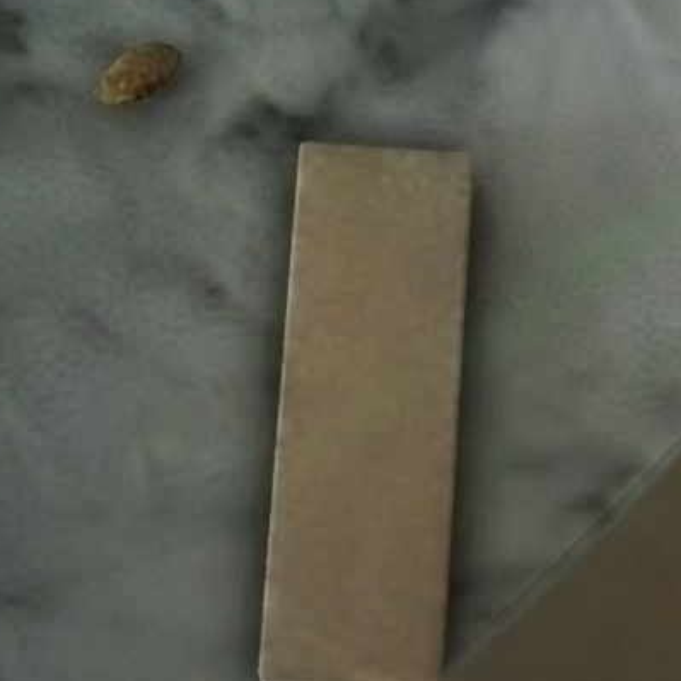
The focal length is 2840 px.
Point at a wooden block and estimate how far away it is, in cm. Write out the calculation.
Position in the image: (366, 526)
Opposite edges: (278, 414), (457, 426)
Size in the image = √((457 − 278)² + (426 − 414)²) = 179 px
Physical size ≈ 2.5 cm
Distance = focal length × physical size ÷ size in the image = 2840 × 2.5 ÷ 179 = 39.7 cm
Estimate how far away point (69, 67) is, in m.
0.42
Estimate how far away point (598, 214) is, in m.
0.42
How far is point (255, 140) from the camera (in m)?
0.42
